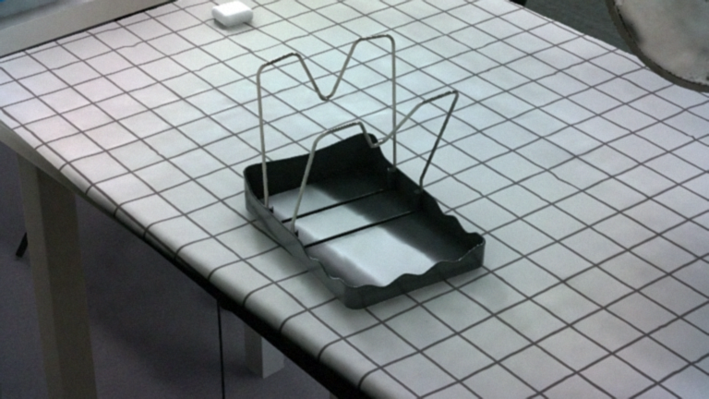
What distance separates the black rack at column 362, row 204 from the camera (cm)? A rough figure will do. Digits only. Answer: 136
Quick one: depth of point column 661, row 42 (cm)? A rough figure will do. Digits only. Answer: 116
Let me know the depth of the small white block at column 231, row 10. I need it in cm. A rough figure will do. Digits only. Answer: 169
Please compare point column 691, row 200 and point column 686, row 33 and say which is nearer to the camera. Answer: point column 686, row 33
